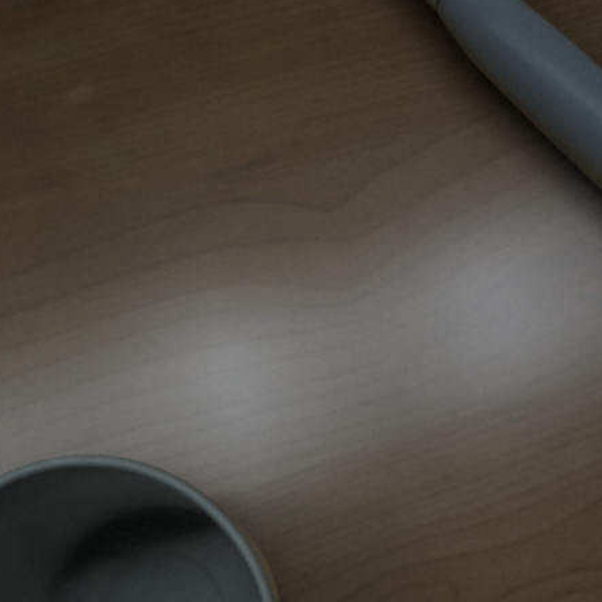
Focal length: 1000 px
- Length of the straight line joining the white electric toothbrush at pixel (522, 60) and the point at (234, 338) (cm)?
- 11.4cm
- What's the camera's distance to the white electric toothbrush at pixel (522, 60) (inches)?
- 11.4in
